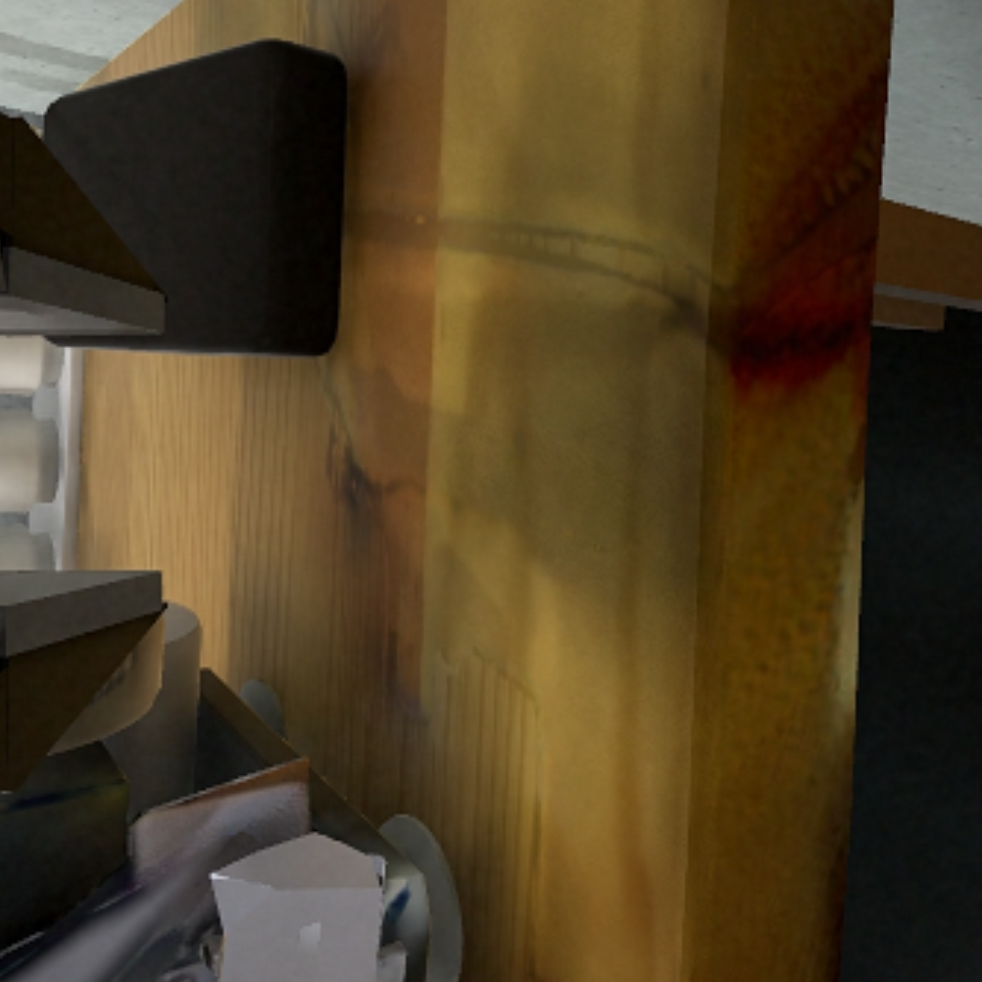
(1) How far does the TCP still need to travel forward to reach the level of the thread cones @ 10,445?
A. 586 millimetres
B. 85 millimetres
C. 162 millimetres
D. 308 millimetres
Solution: D
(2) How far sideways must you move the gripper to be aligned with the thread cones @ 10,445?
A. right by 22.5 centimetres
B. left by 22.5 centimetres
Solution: B
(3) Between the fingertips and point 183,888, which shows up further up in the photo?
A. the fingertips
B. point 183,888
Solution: A
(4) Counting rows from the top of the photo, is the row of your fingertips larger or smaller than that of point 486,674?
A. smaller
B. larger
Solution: A
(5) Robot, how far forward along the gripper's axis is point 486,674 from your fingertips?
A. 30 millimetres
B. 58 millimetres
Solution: B
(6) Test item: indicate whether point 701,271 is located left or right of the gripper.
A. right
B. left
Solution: A
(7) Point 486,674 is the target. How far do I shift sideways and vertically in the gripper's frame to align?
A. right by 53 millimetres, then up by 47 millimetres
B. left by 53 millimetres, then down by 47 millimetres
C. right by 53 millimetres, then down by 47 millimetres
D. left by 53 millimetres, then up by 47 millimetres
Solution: C
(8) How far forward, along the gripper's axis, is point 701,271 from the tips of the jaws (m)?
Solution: 0.011 metres
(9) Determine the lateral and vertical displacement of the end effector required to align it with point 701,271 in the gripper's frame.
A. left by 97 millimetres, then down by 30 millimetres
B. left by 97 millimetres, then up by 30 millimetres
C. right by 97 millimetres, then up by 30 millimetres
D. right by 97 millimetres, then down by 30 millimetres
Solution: C
